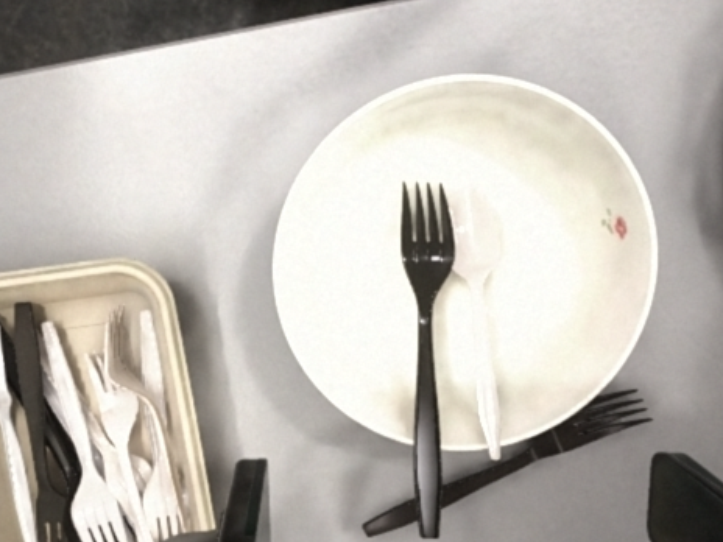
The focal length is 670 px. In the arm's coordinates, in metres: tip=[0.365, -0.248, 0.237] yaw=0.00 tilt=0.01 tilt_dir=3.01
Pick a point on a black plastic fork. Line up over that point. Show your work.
Black plastic fork: at (426, 257)
Spot straight below the gripper: (373, 297)
Gap right in the picture ≈ 0.024 m
Gap up in the picture ≈ 0.027 m
Picture right, in the arm's axes = (cos(yaw), sin(yaw)) = (cos(0.00), sin(0.00)) = (1.000, 0.000)
Picture up, in the arm's axes = (-sin(yaw), cos(yaw)) = (0.000, 1.000)
Move = gap right × picture right + gap up × picture up = 0.024 × (1.000, 0.000) + 0.027 × (0.000, 1.000) = (0.024, 0.027) m
Target = tip + move = (0.365, -0.248) + (0.024, 0.027) = (0.389, -0.221) m
Length of the move = √(0.024² + 0.027²) = 0.036 m
Lined up before the move (within 0.02 m)? 0.036 ≥ 0.02, so no
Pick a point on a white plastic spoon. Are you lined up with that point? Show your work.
White plastic spoon: at (480, 218)
Spot straight below the gripper: (373, 297)
Gap right in the picture ≈ 0.059 m
Gap up in the picture ≈ 0.043 m
Picture right, in the arm's axes = (cos(yaw), sin(yaw)) = (cos(0.00), sin(0.00)) = (1.000, 0.000)
Picture up, in the arm's axes = (-sin(yaw), cos(yaw)) = (0.000, 1.000)
Move = gap right × picture right + gap up × picture up = 0.059 × (1.000, 0.000) + 0.043 × (0.000, 1.000) = (0.059, 0.043) m
Target = tip + move = (0.365, -0.248) + (0.059, 0.043) = (0.424, -0.205) m
Length of the move = √(0.059² + 0.043²) = 0.073 m
Lined up (within 0.02 m)? 0.073 ≥ 0.02, so no
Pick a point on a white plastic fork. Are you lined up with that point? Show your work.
White plastic fork: at (102, 511)
Spot straight below the gripper: (373, 297)
Gap right in the picture ≈ -0.156 m
Gap up in the picture ≈ -0.117 m
Picture right, in the arm's axes = (cos(yaw), sin(yaw)) = (cos(0.00), sin(0.00)) = (1.000, 0.000)
Picture up, in the arm's axes = (-sin(yaw), cos(yaw)) = (0.000, 1.000)
Move = gap right × picture right + gap up × picture up = -0.156 × (1.000, 0.000) + (-0.117) × (0.000, 1.000) = (-0.156, -0.117) m
Target = tip + move = (0.365, -0.248) + (-0.156, -0.117) = (0.209, -0.365) m
Length of the move = √((-0.156)² + (-0.117)²) = 0.195 m
Lined up (within 0.02 m)? 0.195 ≥ 0.02, so no
